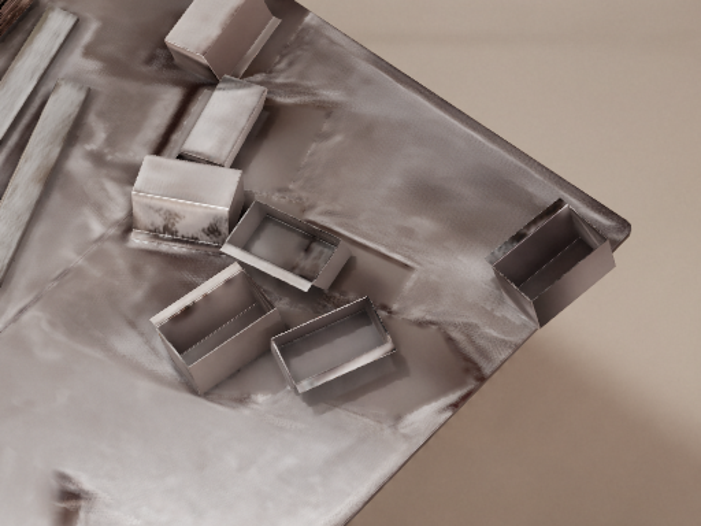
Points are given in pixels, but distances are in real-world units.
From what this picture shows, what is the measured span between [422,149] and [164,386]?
35.0cm

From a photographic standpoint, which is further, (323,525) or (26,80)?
(26,80)

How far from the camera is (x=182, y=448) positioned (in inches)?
80.43

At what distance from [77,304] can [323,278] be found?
0.785 ft

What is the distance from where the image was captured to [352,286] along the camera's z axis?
2.12 metres

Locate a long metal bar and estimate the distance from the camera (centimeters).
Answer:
(28, 67), 227.5 centimeters

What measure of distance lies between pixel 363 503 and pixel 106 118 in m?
0.51

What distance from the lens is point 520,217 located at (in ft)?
7.03

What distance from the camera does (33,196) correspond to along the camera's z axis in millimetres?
2194

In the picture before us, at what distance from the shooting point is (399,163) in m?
2.19

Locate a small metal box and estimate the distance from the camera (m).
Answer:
(203,339), 2.099 m

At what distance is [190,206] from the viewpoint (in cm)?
213.6

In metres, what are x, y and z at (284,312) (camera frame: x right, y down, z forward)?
(-0.062, 0.047, 2.109)

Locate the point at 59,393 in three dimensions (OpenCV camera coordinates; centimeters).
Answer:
(-27.1, 12.2, 208.4)

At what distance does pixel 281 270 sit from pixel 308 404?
130 mm

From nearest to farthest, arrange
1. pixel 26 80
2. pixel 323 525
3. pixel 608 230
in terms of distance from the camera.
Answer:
1. pixel 323 525
2. pixel 608 230
3. pixel 26 80

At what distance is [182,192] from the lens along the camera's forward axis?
2.14 metres

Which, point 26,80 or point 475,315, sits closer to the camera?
point 475,315

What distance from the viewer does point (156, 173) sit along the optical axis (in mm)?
2156
